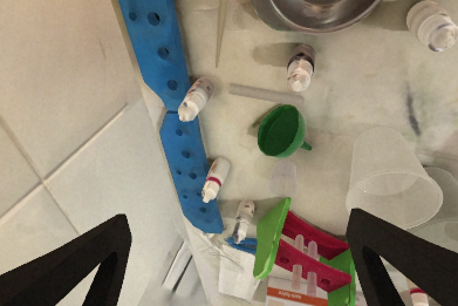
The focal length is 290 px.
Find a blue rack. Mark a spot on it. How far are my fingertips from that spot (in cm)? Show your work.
Where the fingertips would meet: at (239, 223), depth ≈ 11.7 cm
Blue rack: at (137, 8), depth ≈ 25.1 cm
Forward = object depth − fingertip depth = 25.1 − 11.7 = 13.4 cm
Right of the fingertips ≈ -8.8 cm
Down from the fingertips ≈ -16.3 cm
Total distance = √(forward² + right² + down²) = √(13.4² + (-8.8)² + (-16.3)²) = 22.9 cm
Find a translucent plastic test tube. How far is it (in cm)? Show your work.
Location: (250, 90)
Edges: (228, 88), (304, 101)
Span in pixels = √((304 − 228)² + (101 − 88)²) = 77 px
Real span ≈ 7.6 cm
Distance from the camera = focal length × real span ÷ span in pixels = 290 × 7.6 ÷ 77 = 28.6 cm
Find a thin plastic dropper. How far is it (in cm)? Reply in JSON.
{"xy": [223, 6], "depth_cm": 24.0}
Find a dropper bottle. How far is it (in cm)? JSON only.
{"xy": [244, 205], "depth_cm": 39.0}
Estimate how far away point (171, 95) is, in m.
0.301
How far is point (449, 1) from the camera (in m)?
0.209
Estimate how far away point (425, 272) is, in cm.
7.2
